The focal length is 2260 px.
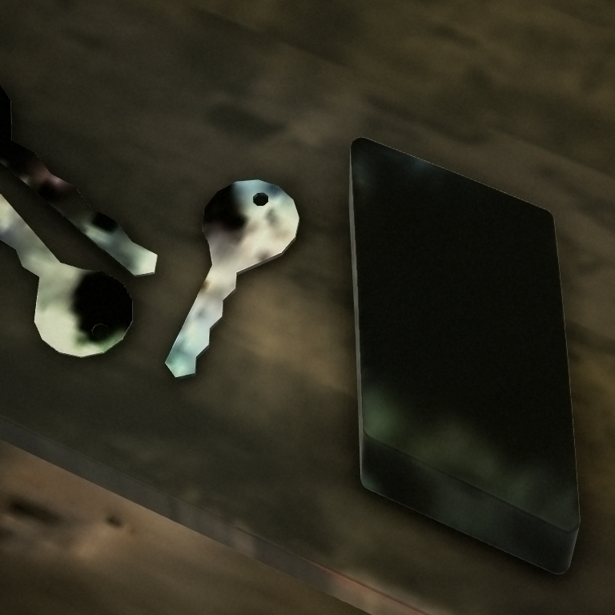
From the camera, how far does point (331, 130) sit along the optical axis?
0.617 m

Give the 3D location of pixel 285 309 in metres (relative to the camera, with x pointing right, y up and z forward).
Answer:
(-0.006, -0.001, 0.588)

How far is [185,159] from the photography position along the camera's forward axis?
61.2 centimetres

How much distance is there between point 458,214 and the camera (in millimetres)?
568

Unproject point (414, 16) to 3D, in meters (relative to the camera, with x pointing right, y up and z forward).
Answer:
(0.030, 0.082, 0.638)

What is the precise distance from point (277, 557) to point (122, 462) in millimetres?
46

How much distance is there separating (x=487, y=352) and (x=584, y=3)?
13.9 centimetres

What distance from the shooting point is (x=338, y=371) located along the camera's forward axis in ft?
1.898

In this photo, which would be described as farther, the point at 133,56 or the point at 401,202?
the point at 133,56

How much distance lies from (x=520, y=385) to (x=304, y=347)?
0.065m

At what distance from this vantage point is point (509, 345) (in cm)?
54.9

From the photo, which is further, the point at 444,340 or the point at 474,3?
the point at 474,3

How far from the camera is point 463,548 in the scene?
553 mm

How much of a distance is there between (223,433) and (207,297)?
1.53 inches

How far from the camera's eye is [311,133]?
0.617 meters

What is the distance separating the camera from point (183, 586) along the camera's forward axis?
2.986 feet

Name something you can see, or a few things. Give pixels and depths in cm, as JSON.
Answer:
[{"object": "key", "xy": [227, 224], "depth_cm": 59.8}]
